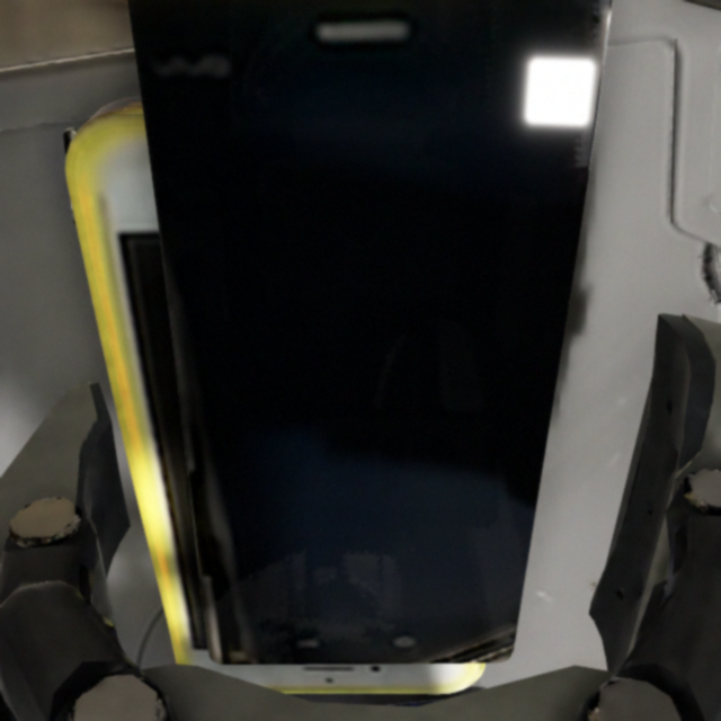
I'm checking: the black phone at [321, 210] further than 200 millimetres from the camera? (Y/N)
N

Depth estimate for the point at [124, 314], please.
147 millimetres

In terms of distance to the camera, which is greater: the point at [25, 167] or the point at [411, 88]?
the point at [25, 167]

